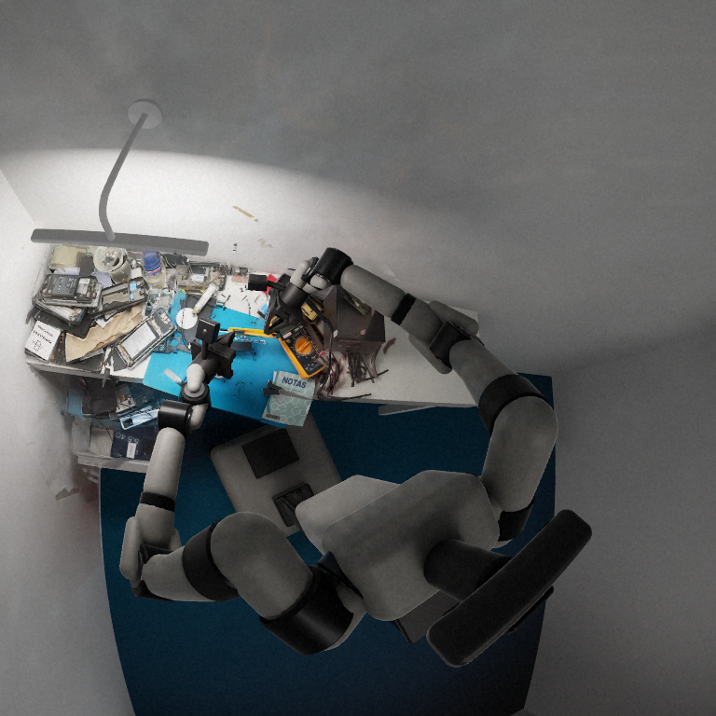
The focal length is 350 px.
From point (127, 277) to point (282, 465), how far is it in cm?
93.9

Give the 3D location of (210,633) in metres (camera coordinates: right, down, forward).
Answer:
(-0.716, 1.335, 1.250)

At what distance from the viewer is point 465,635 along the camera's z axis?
0.193 m

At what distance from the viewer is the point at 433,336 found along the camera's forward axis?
2.132 ft

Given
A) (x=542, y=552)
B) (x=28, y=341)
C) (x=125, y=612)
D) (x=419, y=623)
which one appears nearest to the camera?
(x=542, y=552)

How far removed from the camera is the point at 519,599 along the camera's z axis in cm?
21.0

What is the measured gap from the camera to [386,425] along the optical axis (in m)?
1.829

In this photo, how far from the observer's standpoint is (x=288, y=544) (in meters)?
0.326

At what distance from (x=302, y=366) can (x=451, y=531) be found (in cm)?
63.8

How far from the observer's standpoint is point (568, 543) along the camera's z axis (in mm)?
242

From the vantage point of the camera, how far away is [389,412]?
1708 mm

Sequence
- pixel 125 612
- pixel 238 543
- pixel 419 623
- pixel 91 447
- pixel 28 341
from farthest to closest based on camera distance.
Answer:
pixel 125 612 → pixel 91 447 → pixel 28 341 → pixel 419 623 → pixel 238 543

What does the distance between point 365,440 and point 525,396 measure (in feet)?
4.700

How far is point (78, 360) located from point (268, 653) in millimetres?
1625

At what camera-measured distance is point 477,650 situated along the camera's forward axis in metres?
0.184

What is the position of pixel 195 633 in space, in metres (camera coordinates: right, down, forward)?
(-0.786, 1.331, 1.223)

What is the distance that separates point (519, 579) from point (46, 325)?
42.60 inches

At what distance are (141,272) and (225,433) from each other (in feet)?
2.970

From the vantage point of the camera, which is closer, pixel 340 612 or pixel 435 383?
pixel 340 612

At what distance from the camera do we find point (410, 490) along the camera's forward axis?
0.420 m

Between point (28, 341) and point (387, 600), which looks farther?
point (28, 341)

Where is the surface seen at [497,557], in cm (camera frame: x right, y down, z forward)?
(12.7, 18.2, 27.2)

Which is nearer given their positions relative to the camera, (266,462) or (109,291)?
(109,291)
